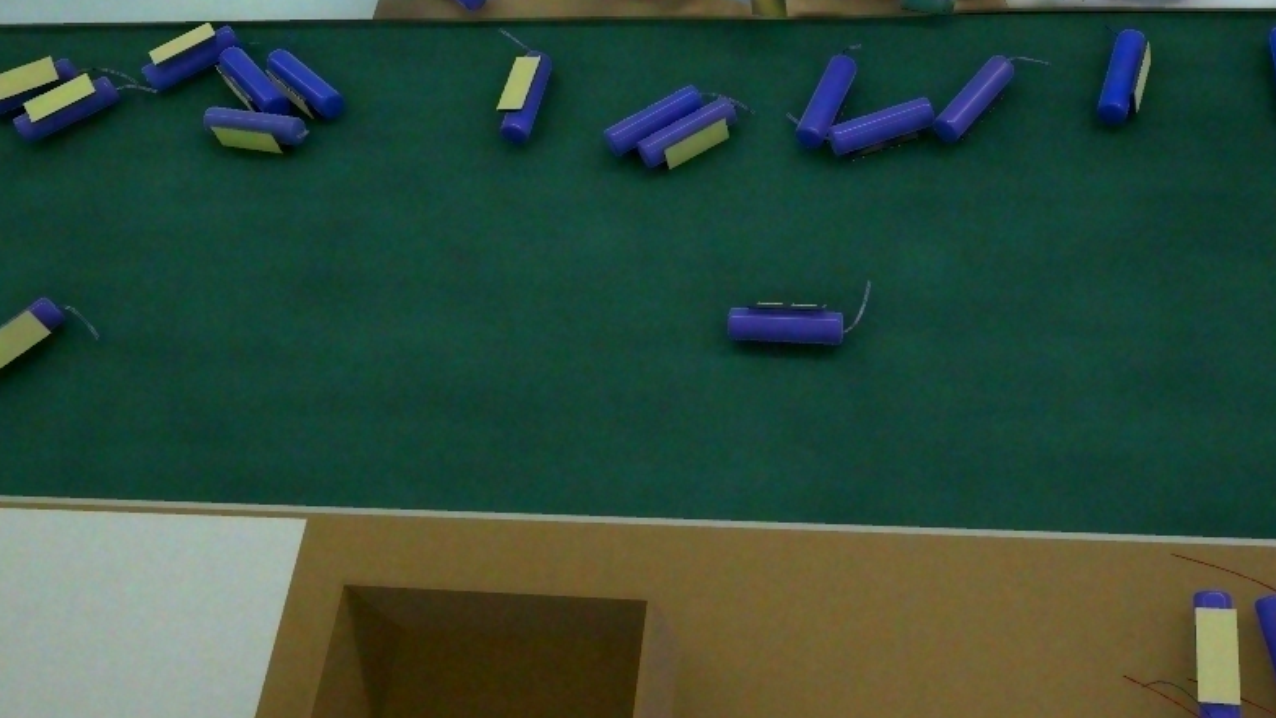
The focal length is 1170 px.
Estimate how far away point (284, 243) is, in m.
0.753
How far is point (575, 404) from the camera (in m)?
0.680
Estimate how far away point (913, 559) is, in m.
0.613
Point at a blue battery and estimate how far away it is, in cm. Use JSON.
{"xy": [174, 72], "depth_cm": 81.5}
